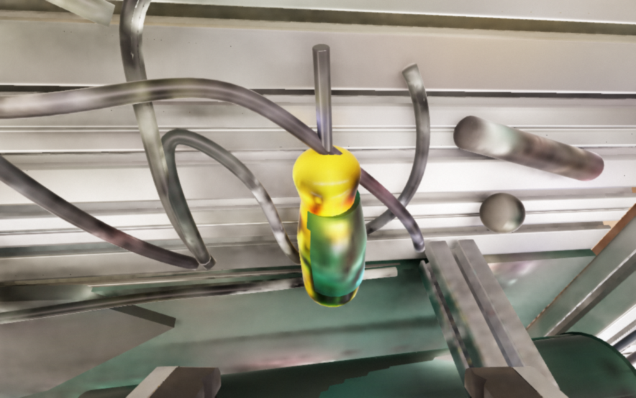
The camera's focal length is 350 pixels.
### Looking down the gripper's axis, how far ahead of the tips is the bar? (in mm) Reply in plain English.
Moving straight along its axis, the tool tip reaches the level of the bar after 82 mm.

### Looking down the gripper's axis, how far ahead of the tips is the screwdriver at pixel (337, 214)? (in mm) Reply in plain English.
Moving straight along its axis, the tool tip reaches the level of the screwdriver after 64 mm.

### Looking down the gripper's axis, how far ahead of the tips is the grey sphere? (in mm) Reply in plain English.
Moving straight along its axis, the tool tip reaches the level of the grey sphere after 105 mm.

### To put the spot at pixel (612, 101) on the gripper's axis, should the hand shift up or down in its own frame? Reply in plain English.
In the end effector's frame, pointing straight at the spot at pixel (612, 101) requires the gripper to move up.

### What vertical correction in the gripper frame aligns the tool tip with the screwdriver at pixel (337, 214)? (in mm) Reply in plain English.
In the gripper frame, the vertical correction needed to align with the screwdriver at pixel (337, 214) is 40 mm up.

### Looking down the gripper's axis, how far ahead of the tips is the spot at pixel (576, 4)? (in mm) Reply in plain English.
Moving straight along its axis, the tool tip reaches the level of the spot at pixel (576, 4) after 52 mm.

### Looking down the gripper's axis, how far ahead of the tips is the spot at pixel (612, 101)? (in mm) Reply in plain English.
Moving straight along its axis, the tool tip reaches the level of the spot at pixel (612, 101) after 96 mm.

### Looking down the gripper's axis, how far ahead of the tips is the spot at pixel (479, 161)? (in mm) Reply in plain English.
Moving straight along its axis, the tool tip reaches the level of the spot at pixel (479, 161) after 98 mm.

